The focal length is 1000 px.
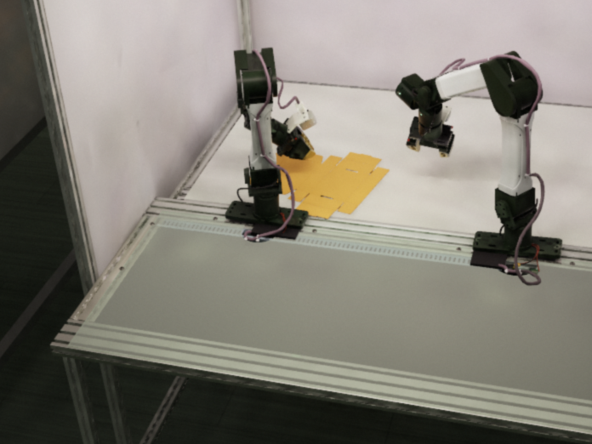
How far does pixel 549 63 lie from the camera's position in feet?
9.478

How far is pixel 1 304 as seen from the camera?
3.525 m

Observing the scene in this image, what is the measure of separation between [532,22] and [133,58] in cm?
116.5

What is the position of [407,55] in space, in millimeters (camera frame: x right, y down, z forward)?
(333, -499, 3001)

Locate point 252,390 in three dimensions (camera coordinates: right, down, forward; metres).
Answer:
(-0.136, 0.524, 3.102)

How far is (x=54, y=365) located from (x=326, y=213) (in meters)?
1.243

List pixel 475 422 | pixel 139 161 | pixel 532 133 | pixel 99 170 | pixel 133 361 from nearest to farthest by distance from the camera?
pixel 475 422 → pixel 133 361 → pixel 99 170 → pixel 139 161 → pixel 532 133

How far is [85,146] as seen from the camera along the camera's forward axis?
2.196 metres

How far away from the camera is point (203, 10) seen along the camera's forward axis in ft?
9.117

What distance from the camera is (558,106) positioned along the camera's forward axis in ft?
9.494

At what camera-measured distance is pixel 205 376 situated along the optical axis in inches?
81.27

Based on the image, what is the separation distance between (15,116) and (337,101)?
94.9 cm

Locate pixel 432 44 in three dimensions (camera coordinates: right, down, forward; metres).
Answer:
(0.404, -0.525, 2.958)

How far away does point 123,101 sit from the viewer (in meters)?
2.355

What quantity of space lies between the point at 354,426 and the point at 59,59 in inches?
57.58

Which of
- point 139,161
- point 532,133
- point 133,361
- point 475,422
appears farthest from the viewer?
point 532,133

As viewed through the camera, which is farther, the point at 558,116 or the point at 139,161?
the point at 558,116

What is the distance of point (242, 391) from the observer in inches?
122.09

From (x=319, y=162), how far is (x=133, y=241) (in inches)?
22.37

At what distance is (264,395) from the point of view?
10.108ft

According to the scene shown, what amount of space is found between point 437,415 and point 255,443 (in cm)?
109.4

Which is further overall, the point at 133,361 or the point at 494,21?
the point at 494,21

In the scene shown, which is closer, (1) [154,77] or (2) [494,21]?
(1) [154,77]
